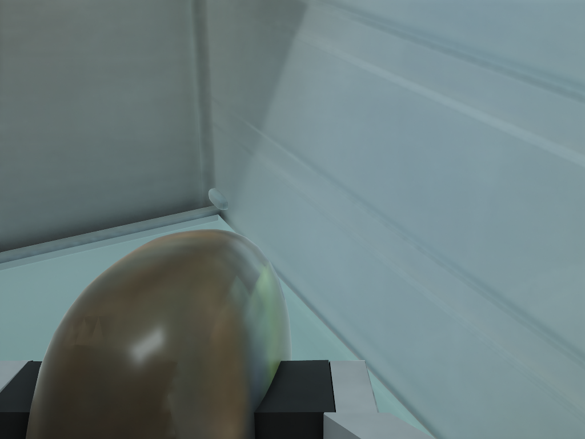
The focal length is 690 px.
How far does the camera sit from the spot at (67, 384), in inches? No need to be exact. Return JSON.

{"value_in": 3}

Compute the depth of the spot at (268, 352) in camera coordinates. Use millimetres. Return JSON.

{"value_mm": 85}

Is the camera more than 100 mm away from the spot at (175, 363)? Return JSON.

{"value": false}

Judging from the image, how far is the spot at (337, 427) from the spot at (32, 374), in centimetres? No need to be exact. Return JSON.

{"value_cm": 4}

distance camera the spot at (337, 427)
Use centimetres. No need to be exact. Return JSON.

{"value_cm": 8}

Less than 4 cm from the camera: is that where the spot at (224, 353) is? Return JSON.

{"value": false}

